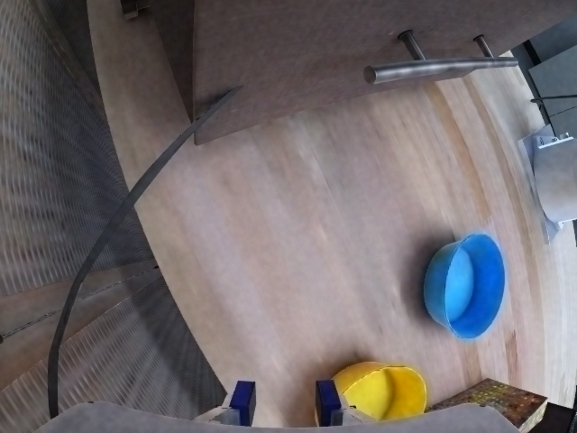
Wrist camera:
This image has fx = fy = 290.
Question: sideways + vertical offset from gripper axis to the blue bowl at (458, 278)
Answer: 20.8 centimetres right, 5.7 centimetres up

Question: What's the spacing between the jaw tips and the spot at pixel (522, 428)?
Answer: approx. 30.0 centimetres

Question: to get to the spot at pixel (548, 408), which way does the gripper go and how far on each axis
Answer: 38.7 centimetres right, 15.9 centimetres down, 8.4 centimetres forward

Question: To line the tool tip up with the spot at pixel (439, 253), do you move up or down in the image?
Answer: up

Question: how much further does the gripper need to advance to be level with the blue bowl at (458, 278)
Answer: approx. 13.1 centimetres

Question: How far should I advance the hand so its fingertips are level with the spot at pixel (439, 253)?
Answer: approx. 11.1 centimetres

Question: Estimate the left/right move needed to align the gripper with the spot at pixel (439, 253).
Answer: 16.8 centimetres right

